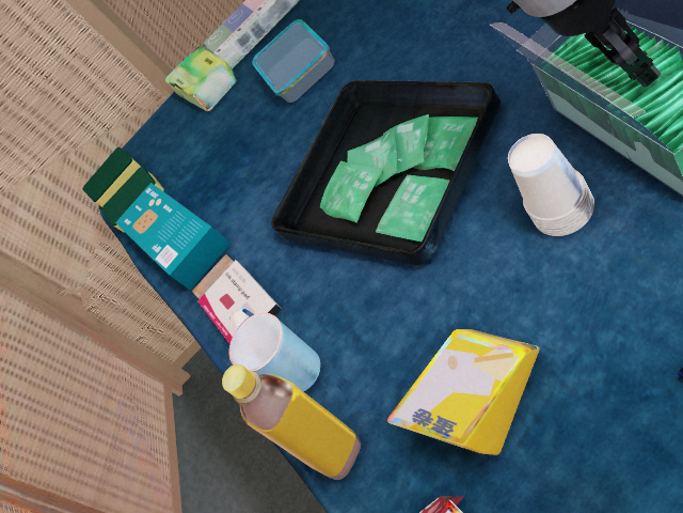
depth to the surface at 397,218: 104.5 centimetres
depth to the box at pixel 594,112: 88.3 centimetres
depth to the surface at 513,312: 88.9 centimetres
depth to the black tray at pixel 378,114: 118.3 centimetres
